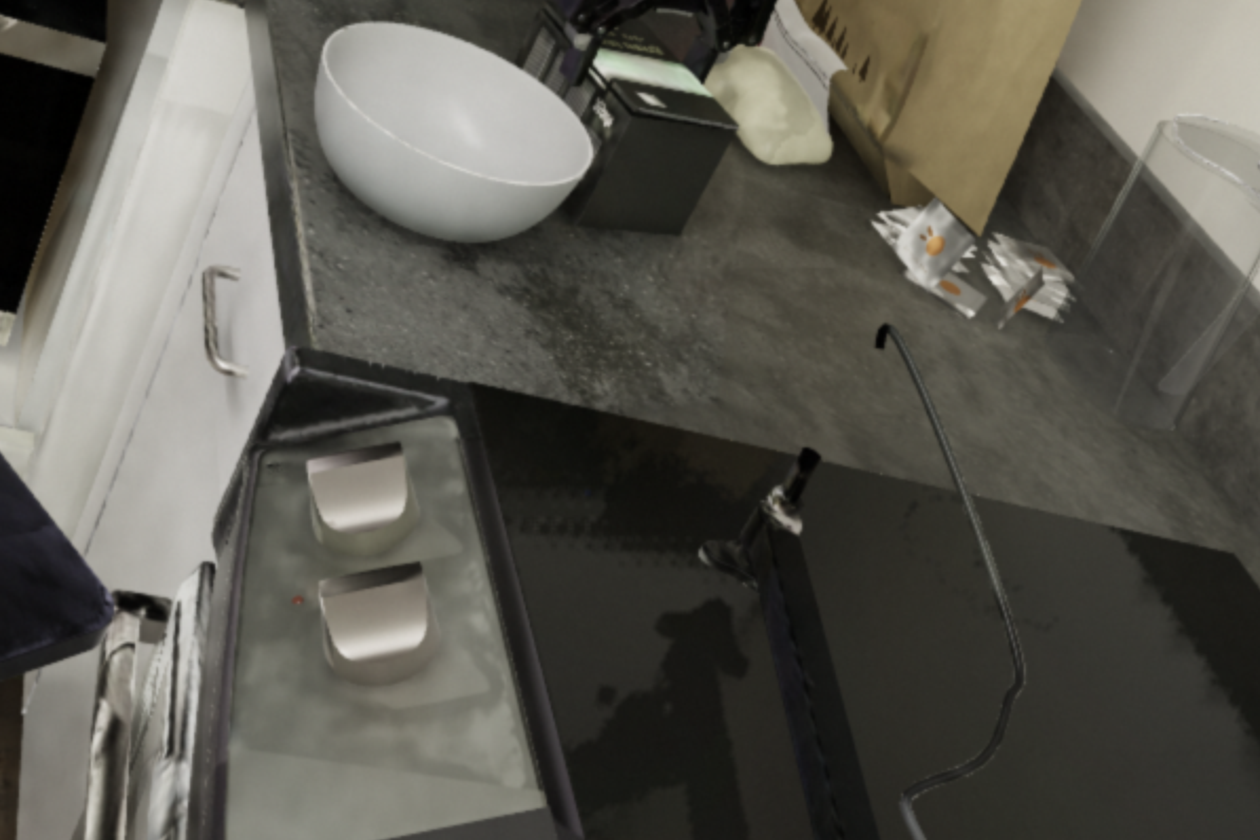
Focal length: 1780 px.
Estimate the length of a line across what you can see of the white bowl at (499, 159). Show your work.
True size ≈ 15.6 cm
Opposite edges: (316, 74), (564, 198)
Size in the image = √((564 − 316)² + (198 − 74)²) = 277 px
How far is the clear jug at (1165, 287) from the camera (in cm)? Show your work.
True size ≈ 10.9 cm
Opposite edges: (1097, 235), (1234, 341)
Size in the image = √((1234 − 1097)² + (341 − 235)²) = 173 px
Depth = focal length × true size ÷ size in the image = 1780 × 10.9 ÷ 173 = 112.2 cm
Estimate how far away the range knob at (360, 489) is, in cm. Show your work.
True size ≈ 4.8 cm
Opposite edges: (353, 449), (372, 554)
Size in the image = √((372 − 353)² + (554 − 449)²) = 107 px
Depth = focal length × true size ÷ size in the image = 1780 × 4.8 ÷ 107 = 79.9 cm
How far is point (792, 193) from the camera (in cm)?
129.3
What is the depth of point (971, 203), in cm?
133.6
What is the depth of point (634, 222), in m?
1.135
